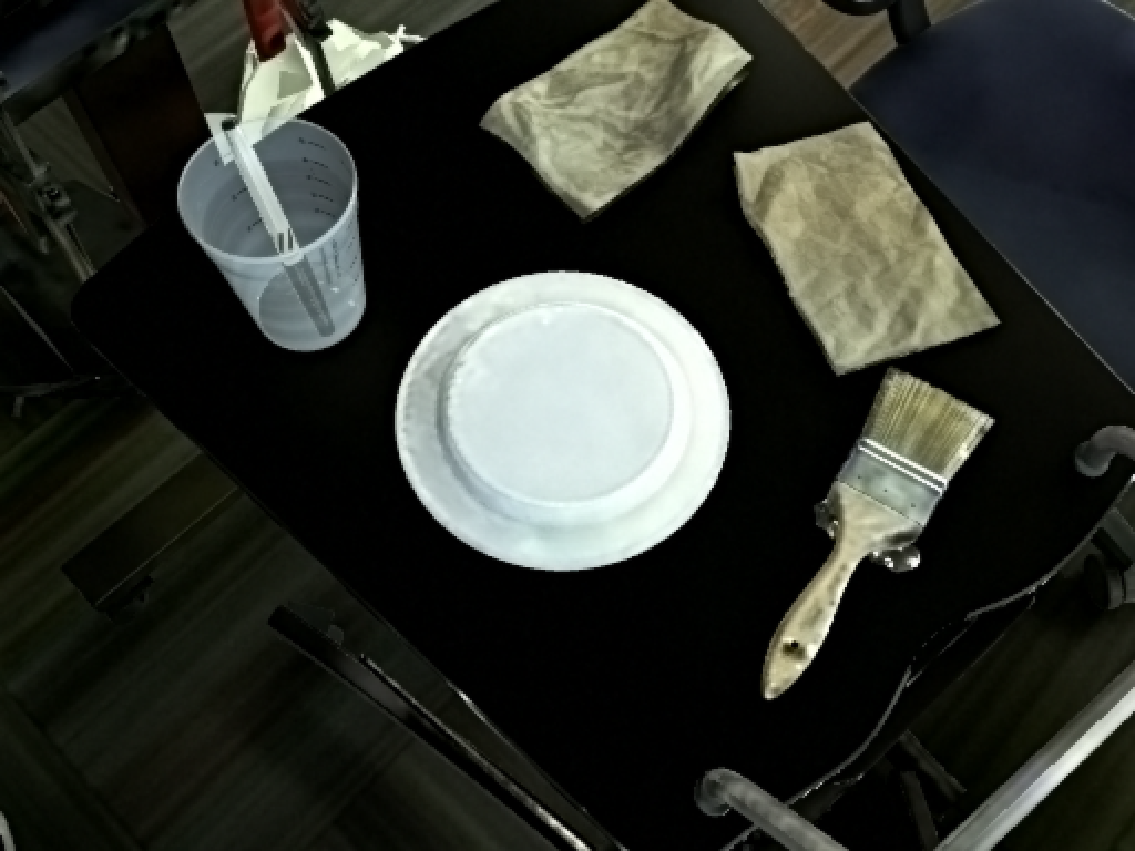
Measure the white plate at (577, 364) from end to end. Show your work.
Physical size ≈ 19.0 cm
Edges: (394, 421), (729, 421)
Size in the image = 729 − 394 = 335 px
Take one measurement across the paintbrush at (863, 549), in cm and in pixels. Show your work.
Physical size ≈ 5.3 cm
Edges: (815, 524), (905, 571)
Size in the image = √((905 − 815)² + (571 − 524)²) = 102 px
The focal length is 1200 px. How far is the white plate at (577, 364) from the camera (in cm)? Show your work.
Depth = focal length × physical size ÷ size in the image = 1200 × 19.0 ÷ 335 = 68.1 cm
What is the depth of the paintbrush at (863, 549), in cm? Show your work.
Depth = focal length × physical size ÷ size in the image = 1200 × 5.3 ÷ 102 = 62.4 cm
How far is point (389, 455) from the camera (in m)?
0.677
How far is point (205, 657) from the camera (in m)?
1.337
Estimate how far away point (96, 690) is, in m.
1.321
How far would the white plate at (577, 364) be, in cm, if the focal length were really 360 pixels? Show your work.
Depth = focal length × physical size ÷ size in the image = 360 × 19.0 ÷ 335 = 20.4 cm
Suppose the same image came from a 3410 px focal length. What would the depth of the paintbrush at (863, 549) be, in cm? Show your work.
Depth = focal length × physical size ÷ size in the image = 3410 × 5.3 ÷ 102 = 177.2 cm
